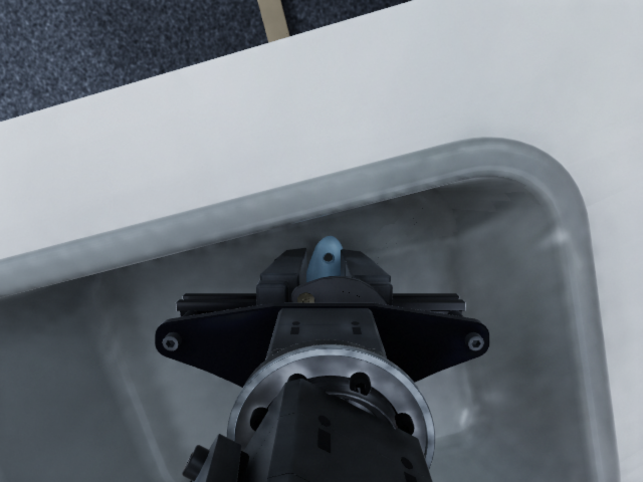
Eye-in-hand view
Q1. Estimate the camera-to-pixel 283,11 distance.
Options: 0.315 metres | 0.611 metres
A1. 0.611 metres

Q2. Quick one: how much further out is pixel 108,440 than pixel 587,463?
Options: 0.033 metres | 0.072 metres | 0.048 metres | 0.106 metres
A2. 0.048 metres

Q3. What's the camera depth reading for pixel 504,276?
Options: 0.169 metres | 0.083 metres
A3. 0.169 metres

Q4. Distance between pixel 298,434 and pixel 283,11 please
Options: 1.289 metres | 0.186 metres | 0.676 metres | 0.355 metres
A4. 0.676 metres

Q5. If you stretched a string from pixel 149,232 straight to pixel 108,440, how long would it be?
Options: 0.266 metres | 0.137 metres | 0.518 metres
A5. 0.137 metres

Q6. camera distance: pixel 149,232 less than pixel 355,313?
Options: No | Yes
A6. No

